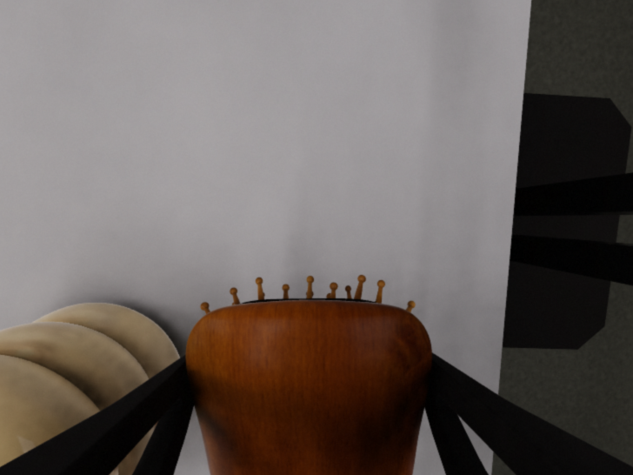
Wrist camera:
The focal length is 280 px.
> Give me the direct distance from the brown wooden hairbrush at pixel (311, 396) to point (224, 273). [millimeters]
113 millimeters
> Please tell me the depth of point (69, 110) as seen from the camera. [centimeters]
16.4 centimeters
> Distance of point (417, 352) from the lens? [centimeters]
8.5 centimeters
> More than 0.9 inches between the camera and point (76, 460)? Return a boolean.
true
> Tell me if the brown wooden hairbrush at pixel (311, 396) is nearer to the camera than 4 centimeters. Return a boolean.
false
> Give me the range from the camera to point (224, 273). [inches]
7.0 inches
